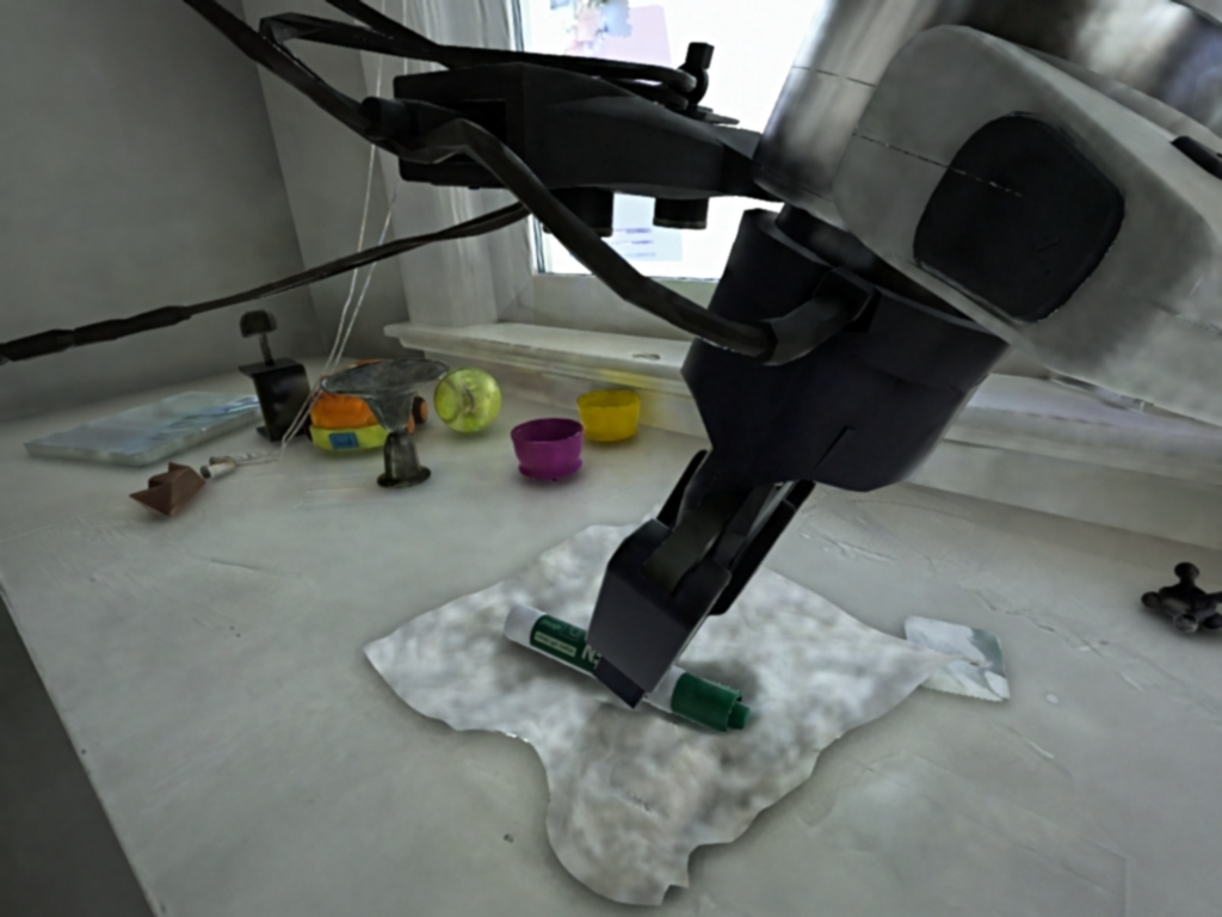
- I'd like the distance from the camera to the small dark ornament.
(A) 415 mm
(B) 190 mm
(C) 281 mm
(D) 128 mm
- (C)
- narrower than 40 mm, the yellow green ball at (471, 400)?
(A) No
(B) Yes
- (A)
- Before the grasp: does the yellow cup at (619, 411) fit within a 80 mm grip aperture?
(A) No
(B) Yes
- (B)
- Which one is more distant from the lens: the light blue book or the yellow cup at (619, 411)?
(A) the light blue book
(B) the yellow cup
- (A)
